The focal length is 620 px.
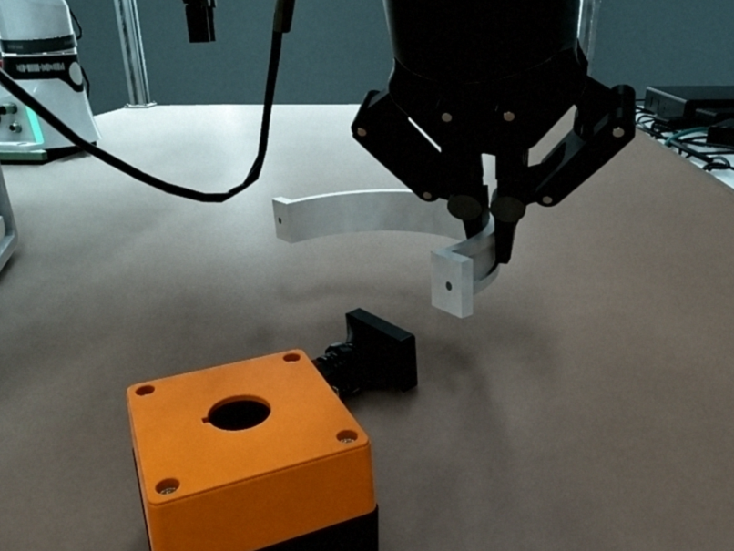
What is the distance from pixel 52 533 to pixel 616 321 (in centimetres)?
36.5

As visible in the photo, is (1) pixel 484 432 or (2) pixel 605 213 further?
(2) pixel 605 213

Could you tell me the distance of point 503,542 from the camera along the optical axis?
252mm

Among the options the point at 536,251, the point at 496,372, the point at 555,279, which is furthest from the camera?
the point at 536,251

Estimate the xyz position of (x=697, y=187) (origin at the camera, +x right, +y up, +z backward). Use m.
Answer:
(0.401, 0.107, -0.778)

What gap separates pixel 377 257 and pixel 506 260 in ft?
0.755

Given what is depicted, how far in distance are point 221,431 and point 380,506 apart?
0.096m

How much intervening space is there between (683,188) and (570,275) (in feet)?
1.139

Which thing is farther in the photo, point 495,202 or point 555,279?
point 555,279

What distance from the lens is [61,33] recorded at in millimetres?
974

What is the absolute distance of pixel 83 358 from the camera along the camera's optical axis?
397 mm

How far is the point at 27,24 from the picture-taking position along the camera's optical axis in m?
0.939

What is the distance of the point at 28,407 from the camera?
0.345 meters

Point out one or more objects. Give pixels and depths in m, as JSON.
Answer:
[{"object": "white curved band", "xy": [463, 272], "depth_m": 0.293}]

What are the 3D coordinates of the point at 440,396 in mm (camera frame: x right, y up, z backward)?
(41, -69, -352)

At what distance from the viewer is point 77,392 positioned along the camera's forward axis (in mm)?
359

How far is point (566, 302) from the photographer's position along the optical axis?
0.469 m

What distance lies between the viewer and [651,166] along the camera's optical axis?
2.920 feet
